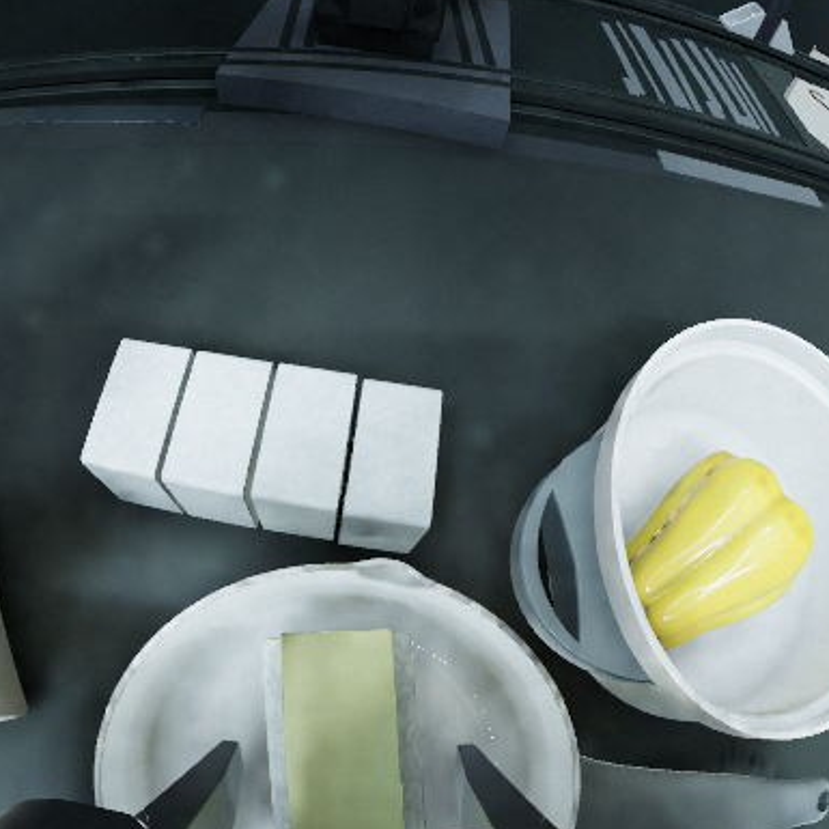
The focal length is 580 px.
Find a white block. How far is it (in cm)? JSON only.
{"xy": [293, 448], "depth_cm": 14.0}
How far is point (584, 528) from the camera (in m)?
0.121
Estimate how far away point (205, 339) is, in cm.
19.6
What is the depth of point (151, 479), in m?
0.134
